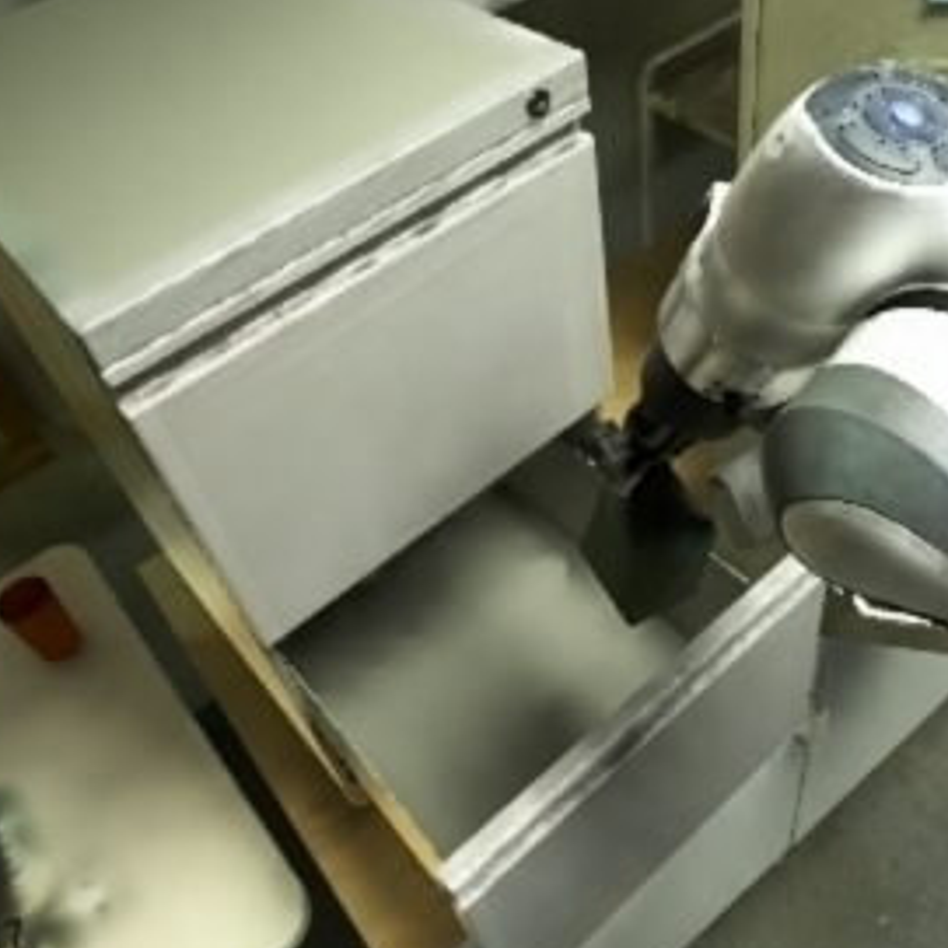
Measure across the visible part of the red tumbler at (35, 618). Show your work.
True size: about 13.2 cm
Edge pixels: (12, 584), (65, 660)
Size in pixels = sqrt((65 - 12)^2 + (660 - 584)^2) = 93 px
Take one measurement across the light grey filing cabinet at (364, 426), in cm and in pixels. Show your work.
True size: about 47.3 cm
Edge pixels: (168, 555), (604, 270)
Size in pixels = sqrt((604 - 168)^2 + (555 - 270)^2) = 521 px
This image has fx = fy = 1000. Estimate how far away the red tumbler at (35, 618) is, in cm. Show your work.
Depth = focal length * true size / size in pixels = 1000 * 13.2 / 93 = 141.9 cm
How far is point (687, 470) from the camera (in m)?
1.293
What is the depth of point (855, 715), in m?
1.495
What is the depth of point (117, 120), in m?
0.703
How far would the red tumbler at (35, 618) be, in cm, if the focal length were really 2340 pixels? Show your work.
Depth = focal length * true size / size in pixels = 2340 * 13.2 / 93 = 332.1 cm
